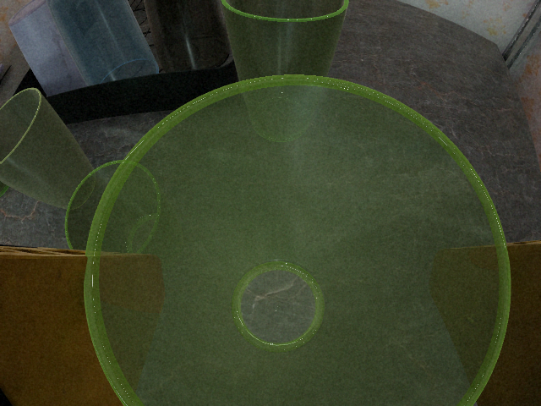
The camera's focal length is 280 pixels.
Query: Depth estimate for pixel [24, 79], please.
Result: It's 0.22 m away.
Query: Depth estimate for pixel [66, 60], please.
Result: It's 0.22 m away.
Query: Depth estimate for pixel [540, 56], please.
Result: It's 0.29 m away.
Query: Depth estimate for pixel [527, 169], please.
Result: It's 0.25 m away.
